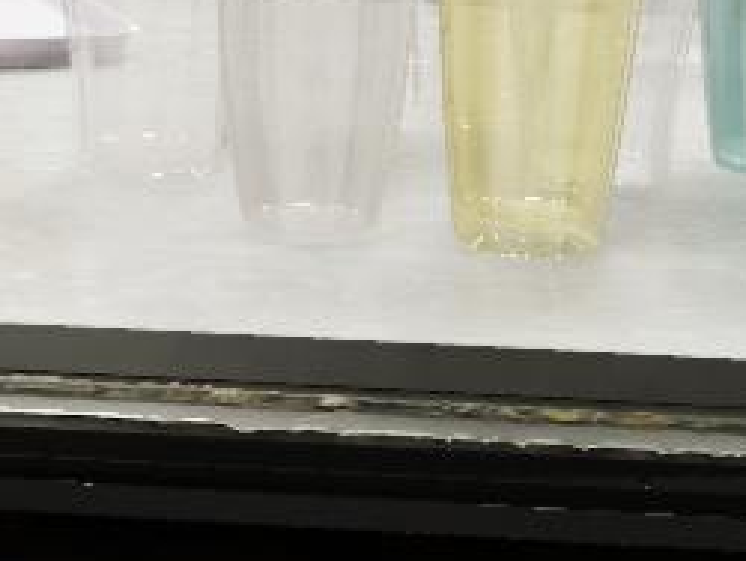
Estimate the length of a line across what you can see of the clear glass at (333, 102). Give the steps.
Real span ≈ 6.8 cm
Opposite edges: (224, 102), (402, 102)
Apparent span = 402 - 224 = 178 px
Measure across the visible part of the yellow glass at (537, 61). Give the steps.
Real span ≈ 7.3 cm
Opposite edges: (439, 61), (631, 61)
Apparent span = 631 - 439 = 192 px
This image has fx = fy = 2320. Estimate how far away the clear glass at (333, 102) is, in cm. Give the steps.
Depth = focal length * real span / apparent span = 2320 * 6.8 / 178 = 88.6 cm
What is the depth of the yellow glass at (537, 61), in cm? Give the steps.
Depth = focal length * real span / apparent span = 2320 * 7.3 / 192 = 88.2 cm
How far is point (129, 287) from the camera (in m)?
0.822
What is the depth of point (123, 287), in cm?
82.2
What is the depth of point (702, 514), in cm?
74.0
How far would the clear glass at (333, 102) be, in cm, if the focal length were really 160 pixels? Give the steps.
Depth = focal length * real span / apparent span = 160 * 6.8 / 178 = 6.1 cm
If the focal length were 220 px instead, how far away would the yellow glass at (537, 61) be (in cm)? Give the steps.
Depth = focal length * real span / apparent span = 220 * 7.3 / 192 = 8.4 cm
